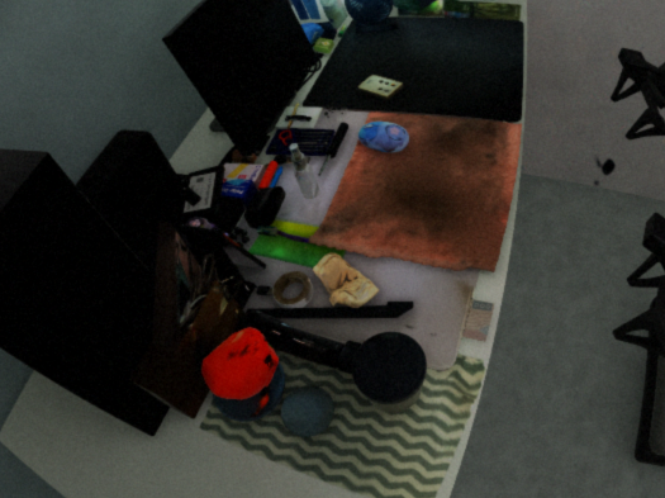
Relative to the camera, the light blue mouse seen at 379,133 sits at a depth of 78 cm.
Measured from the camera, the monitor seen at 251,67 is 76 cm away.
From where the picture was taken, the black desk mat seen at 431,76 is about 90 cm away.
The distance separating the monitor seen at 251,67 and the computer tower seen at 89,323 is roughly 52 cm.
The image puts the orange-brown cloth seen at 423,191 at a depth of 72 cm.
